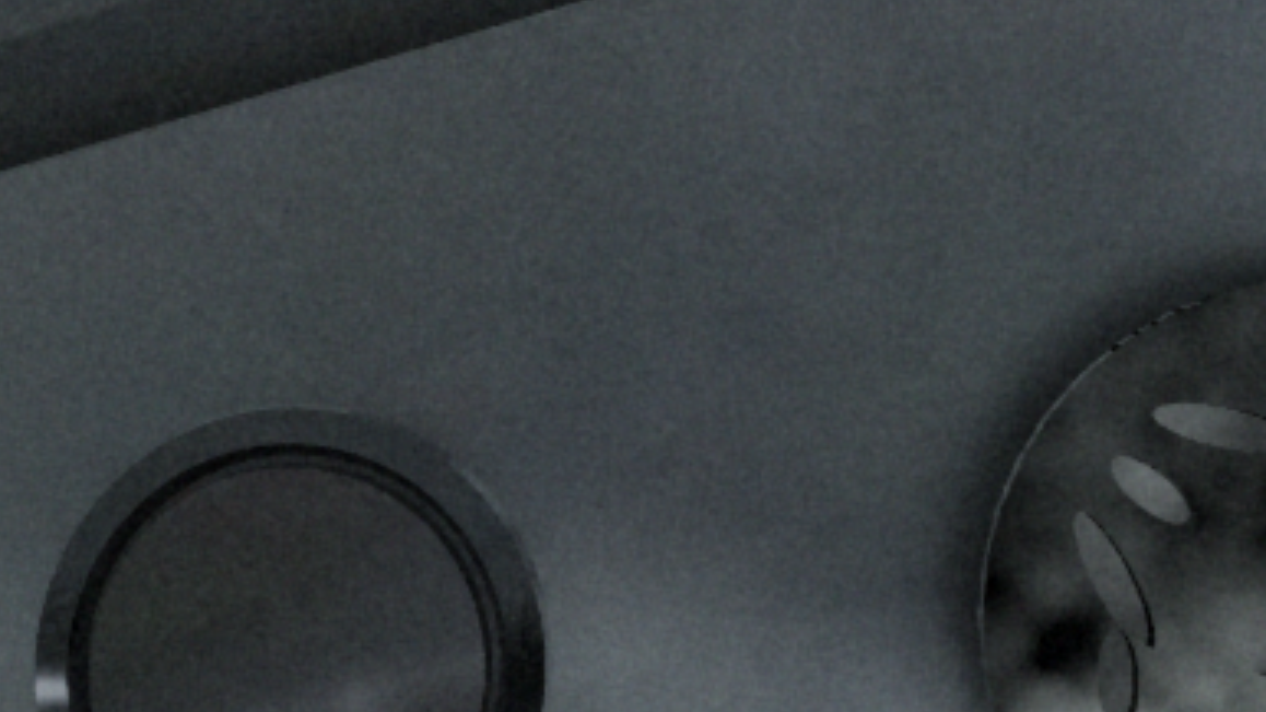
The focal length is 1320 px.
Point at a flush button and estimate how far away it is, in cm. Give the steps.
Pixel: (355, 684)
Opposite edges: (91, 667), (491, 667)
Size in pixels = 491 − 91 = 400 px
Physical size ≈ 5.1 cm
Distance = focal length × physical size ÷ size in pixels = 1320 × 5.1 ÷ 400 = 16.8 cm
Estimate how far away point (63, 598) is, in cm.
16.6
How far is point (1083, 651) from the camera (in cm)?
15.5
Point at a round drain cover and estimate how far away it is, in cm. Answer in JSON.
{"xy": [1257, 552], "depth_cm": 15.5}
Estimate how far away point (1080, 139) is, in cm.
16.7
